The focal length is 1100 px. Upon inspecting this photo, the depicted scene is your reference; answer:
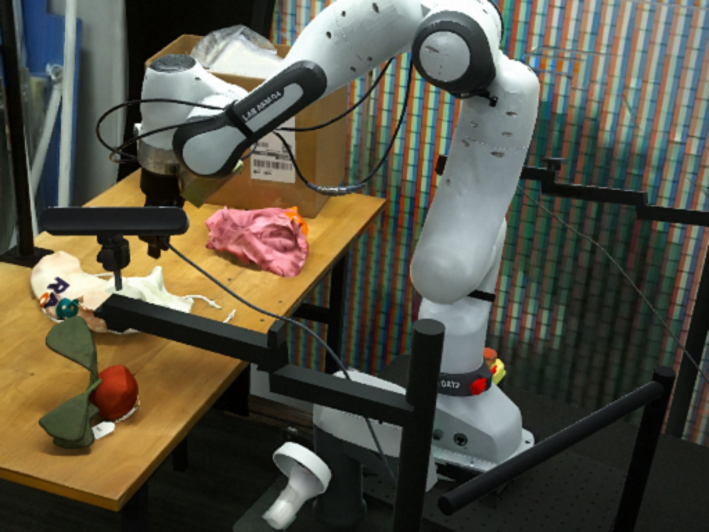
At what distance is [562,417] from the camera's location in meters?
1.980

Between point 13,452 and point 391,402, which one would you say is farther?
point 13,452

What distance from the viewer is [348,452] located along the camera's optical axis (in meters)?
1.631

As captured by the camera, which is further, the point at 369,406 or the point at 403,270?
the point at 403,270

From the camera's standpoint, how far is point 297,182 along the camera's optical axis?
2.399 metres

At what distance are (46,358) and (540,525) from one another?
33.94 inches

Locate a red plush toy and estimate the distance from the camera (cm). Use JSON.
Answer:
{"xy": [74, 430], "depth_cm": 162.3}

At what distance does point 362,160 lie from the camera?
2.811 meters

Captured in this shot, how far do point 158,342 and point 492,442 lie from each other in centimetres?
61.1

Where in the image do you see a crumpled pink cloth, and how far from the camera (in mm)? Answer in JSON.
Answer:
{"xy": [249, 241], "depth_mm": 2173}

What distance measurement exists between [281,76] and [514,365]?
1.516 metres

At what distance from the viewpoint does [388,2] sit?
150.7 cm

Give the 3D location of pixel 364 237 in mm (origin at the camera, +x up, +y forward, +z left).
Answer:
(75, 2895, -27)

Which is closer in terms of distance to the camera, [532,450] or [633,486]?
[532,450]

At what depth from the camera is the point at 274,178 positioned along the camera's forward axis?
239.9cm

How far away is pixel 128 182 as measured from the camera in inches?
100.93

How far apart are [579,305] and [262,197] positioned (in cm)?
85.9

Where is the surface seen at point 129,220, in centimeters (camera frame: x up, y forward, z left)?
(5.3, 129.6, 26.6)

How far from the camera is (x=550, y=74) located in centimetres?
254.3
